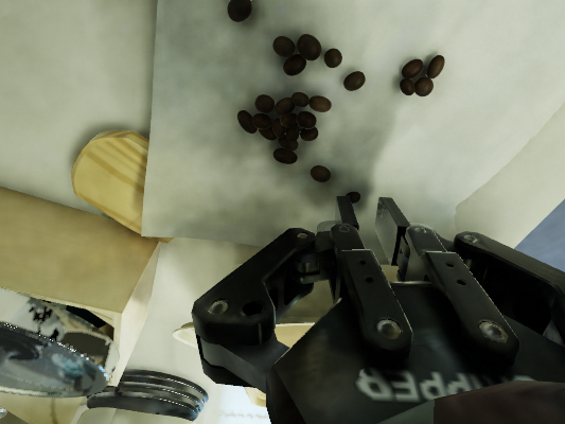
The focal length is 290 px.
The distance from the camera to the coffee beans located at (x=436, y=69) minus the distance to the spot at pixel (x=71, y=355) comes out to -0.045 meters.
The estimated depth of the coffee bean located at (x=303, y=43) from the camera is 0.121 meters.
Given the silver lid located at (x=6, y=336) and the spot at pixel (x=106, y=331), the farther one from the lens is the spot at pixel (x=106, y=331).
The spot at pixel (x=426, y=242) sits 0.113 meters from the camera.
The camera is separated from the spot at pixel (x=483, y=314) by 0.073 meters.
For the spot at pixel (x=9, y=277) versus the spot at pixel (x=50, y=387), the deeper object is the spot at pixel (x=50, y=387).
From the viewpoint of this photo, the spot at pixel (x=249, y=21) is 0.123 meters away.
